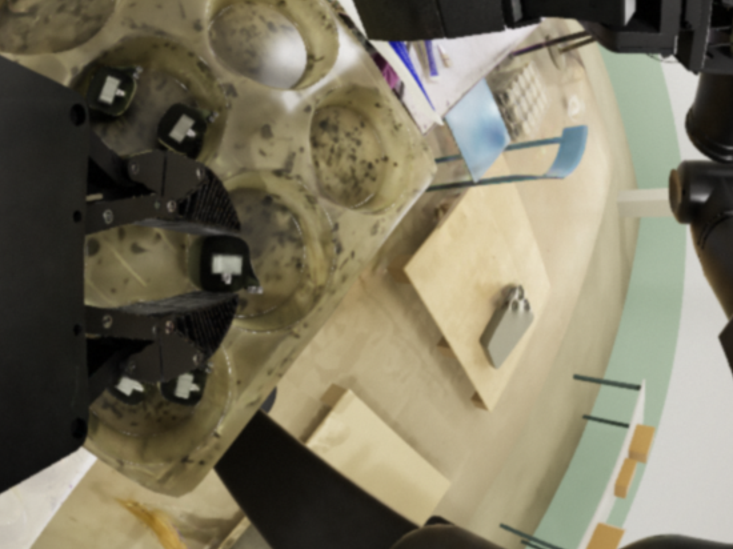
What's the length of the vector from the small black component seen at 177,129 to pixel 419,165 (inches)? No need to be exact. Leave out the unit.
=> 8
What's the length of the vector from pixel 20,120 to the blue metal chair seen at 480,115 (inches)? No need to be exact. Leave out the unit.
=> 56
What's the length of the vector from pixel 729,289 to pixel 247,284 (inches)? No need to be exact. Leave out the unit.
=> 14
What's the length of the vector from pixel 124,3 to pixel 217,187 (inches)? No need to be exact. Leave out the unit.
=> 6
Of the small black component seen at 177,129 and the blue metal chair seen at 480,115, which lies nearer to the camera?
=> small black component
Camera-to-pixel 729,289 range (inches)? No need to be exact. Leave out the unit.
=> 8
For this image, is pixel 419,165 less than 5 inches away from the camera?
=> No
